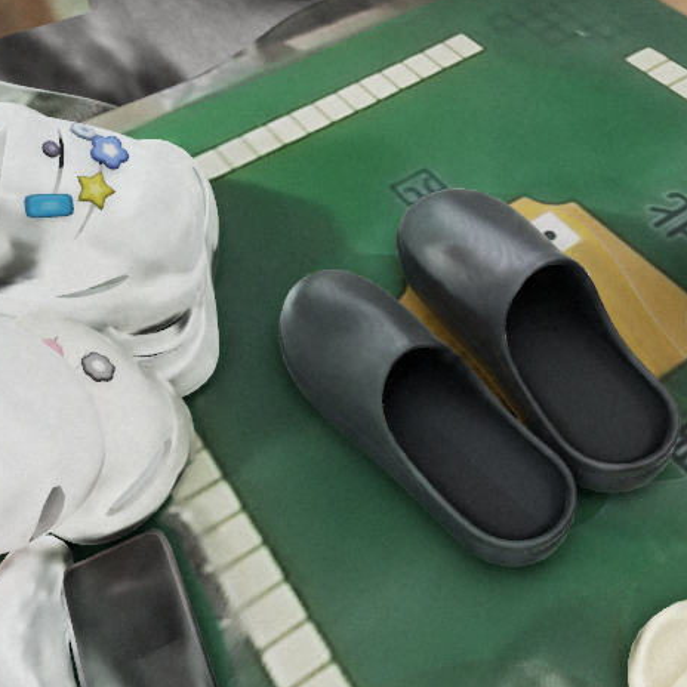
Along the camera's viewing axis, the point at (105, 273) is 20.7in out.
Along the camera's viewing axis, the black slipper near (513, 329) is 23.5in out.
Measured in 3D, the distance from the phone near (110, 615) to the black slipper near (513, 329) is 14.5in.
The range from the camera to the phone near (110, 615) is 19.8in.
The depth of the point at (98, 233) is 20.2in.
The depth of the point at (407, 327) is 20.9in.
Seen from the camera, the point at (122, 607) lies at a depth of 19.9in.
